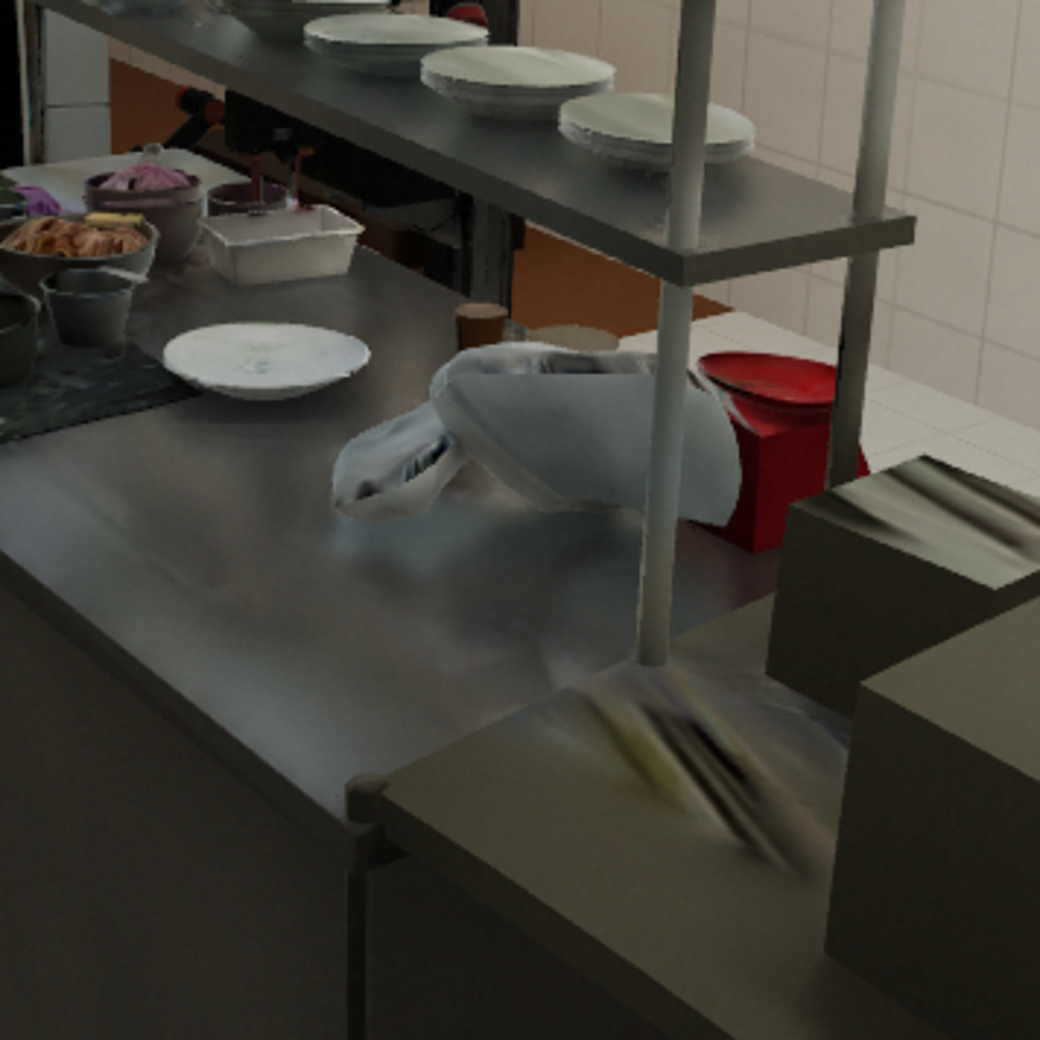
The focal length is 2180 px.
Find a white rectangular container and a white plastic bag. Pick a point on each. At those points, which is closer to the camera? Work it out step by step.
White rectangular container: at (238, 258), depth: about 320.5 cm
White plastic bag: at (503, 401), depth: about 243.5 cm
Compare the depths: 243.5 < 320.5
Answer: white plastic bag
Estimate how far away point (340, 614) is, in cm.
225.9
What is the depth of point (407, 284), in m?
3.296
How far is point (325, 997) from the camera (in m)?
2.005
